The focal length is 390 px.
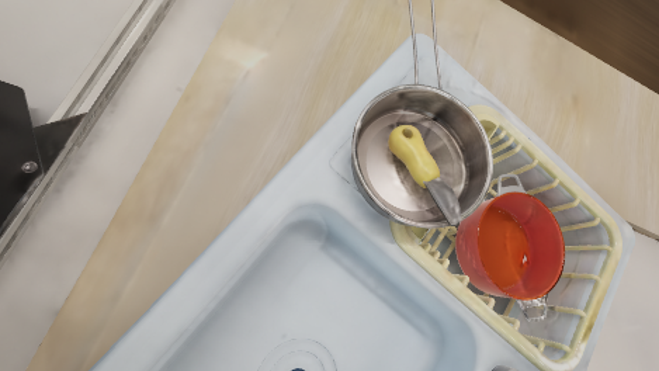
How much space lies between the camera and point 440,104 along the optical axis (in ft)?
0.883

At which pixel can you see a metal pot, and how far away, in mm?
(454,141), 283 mm

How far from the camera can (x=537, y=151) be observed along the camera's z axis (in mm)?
295

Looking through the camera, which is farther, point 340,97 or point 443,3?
point 443,3

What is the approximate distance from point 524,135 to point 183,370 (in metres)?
0.302

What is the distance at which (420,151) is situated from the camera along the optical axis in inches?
9.83

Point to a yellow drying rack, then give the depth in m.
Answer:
[493,321], 0.258 m

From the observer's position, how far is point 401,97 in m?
0.266

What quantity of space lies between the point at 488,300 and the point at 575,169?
0.249m

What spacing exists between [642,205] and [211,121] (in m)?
0.499

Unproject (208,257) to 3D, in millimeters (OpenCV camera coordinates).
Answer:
(-67, 41, 245)

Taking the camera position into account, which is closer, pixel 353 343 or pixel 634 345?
pixel 353 343

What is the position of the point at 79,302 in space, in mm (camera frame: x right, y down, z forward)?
(-165, 78, 307)

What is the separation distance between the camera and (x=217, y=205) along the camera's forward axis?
1.098 feet

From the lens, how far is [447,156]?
0.279 m

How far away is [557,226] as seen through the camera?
30.3 centimetres

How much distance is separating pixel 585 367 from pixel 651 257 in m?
0.256

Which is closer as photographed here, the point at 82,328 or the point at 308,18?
the point at 82,328

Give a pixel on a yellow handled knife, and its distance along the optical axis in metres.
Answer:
[418, 155], 0.248 metres

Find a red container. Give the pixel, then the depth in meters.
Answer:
[524,270], 0.332 meters

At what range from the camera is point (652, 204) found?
16.70 inches
